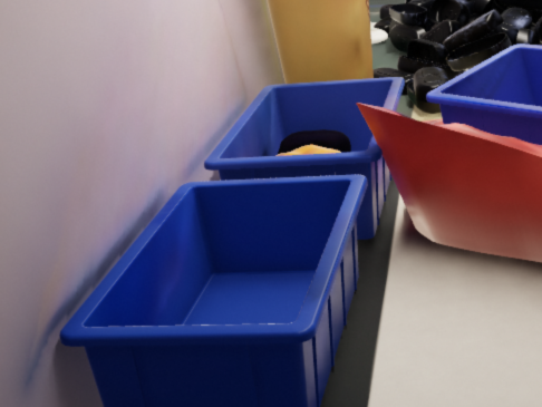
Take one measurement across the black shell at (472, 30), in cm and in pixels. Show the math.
Real size ≈ 5.6 cm
Opposite edges: (445, 48), (500, 14)
Size in the image = sqrt((500 - 445)^2 + (48 - 14)^2) = 65 px
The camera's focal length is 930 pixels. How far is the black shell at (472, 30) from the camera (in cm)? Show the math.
Depth = focal length * real size / size in the image = 930 * 5.6 / 65 = 80.1 cm
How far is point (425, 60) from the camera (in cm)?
80.9
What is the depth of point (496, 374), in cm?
38.7
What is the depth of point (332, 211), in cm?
47.2
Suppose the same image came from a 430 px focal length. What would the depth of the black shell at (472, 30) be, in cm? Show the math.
Depth = focal length * real size / size in the image = 430 * 5.6 / 65 = 37.0 cm
